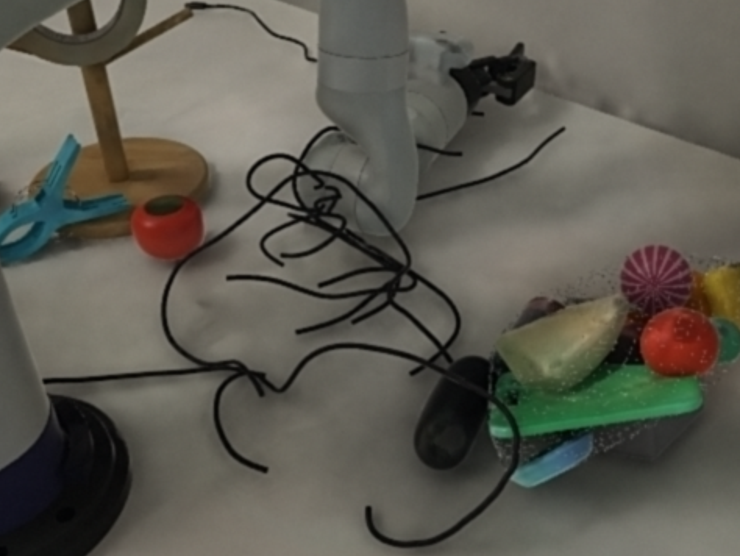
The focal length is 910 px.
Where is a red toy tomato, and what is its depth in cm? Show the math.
Location: (152, 228)
Edge pixels: (131, 228), (206, 228)
Size in the image = 206 - 131 = 75 px
True size ≈ 5.9 cm
Depth = focal length * true size / size in the image = 910 * 5.9 / 75 = 71.6 cm
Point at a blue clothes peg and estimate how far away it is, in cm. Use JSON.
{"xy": [46, 206], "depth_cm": 75.4}
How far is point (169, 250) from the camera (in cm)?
73.5
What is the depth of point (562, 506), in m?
0.537
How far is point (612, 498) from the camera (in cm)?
54.1
